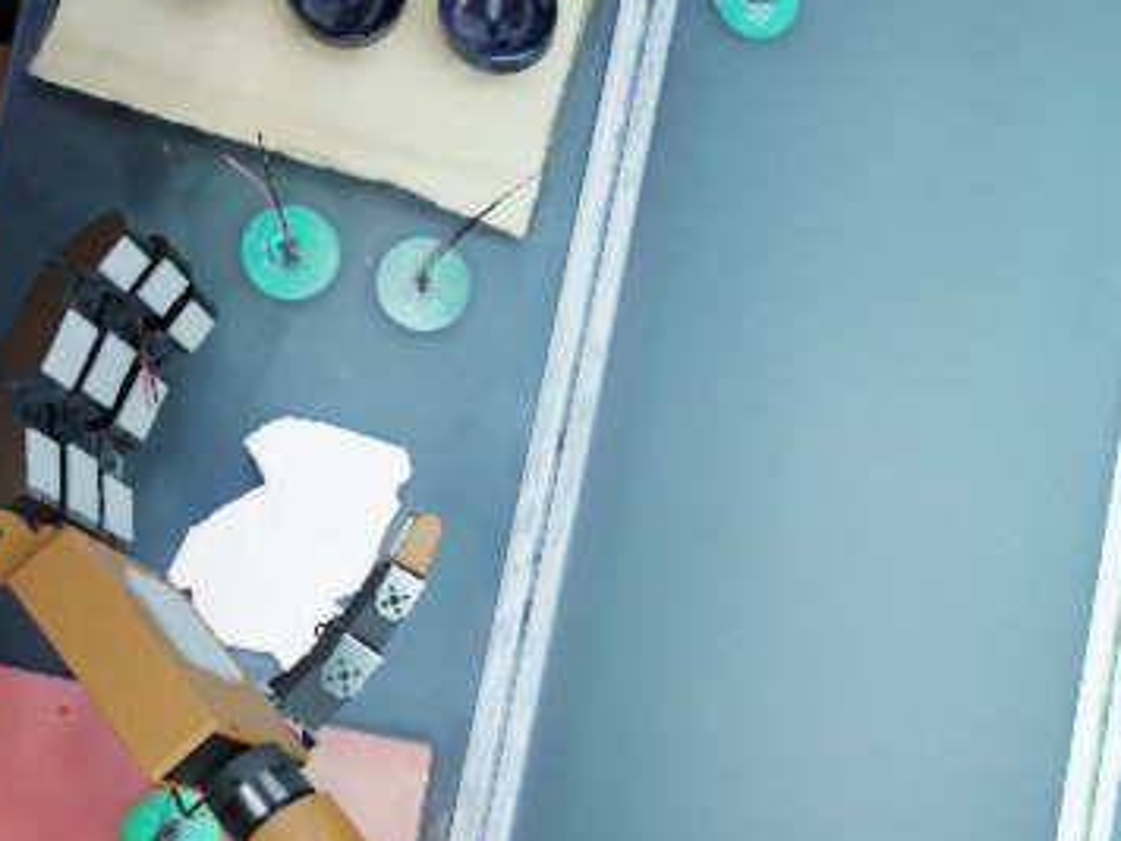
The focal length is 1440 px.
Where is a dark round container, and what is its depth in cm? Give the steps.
Position in the image: (473, 29)
Edge pixels: (438, 14), (557, 14)
Size in pixels = 557 - 438 = 119 px
Real size ~ 7.6 cm
Depth = focal length * real size / size in pixels = 1440 * 7.6 / 119 = 92.0 cm
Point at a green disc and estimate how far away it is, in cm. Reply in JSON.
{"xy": [417, 294], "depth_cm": 91.5}
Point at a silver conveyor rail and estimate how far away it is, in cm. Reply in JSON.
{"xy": [543, 533], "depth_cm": 92.8}
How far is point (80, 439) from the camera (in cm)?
72.9
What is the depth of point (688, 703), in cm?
94.0
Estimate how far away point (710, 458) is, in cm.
95.4
